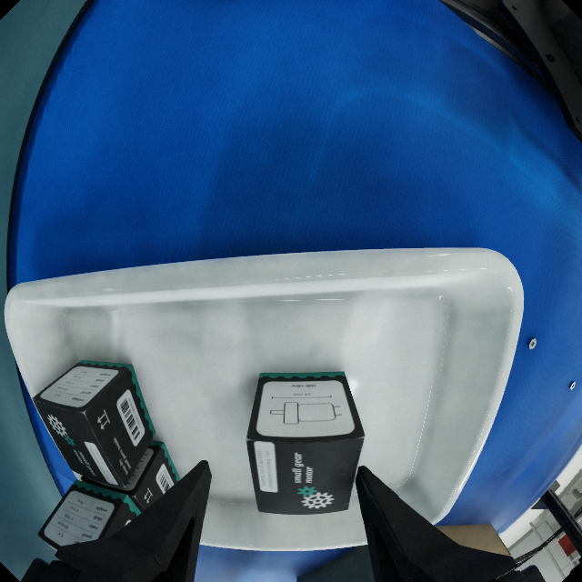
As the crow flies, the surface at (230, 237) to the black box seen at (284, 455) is 0.104 m.
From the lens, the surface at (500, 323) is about 0.106 m away.
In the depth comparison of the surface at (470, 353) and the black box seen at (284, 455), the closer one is the black box seen at (284, 455).
